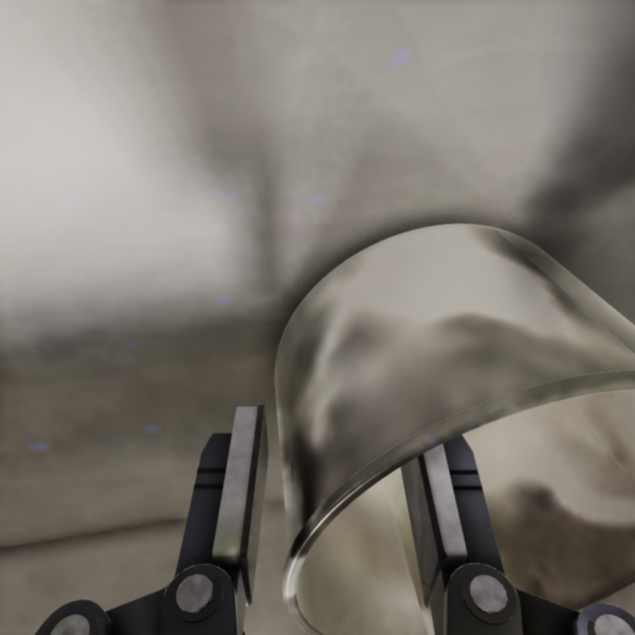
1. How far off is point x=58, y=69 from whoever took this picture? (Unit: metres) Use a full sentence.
Point x=58, y=69 lies at roughly 0.101 metres from the camera.
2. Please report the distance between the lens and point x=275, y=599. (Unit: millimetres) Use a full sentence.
The depth of point x=275, y=599 is 176 millimetres.
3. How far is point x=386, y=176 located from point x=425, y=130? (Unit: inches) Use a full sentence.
Taking depth into account, point x=386, y=176 and point x=425, y=130 are 0.5 inches apart.
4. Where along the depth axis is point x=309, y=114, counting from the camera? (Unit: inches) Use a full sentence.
Point x=309, y=114 has a depth from the camera of 4.5 inches.
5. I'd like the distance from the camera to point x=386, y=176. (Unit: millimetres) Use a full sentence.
Seen from the camera, point x=386, y=176 lies at a depth of 127 millimetres.
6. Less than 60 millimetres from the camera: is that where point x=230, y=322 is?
No
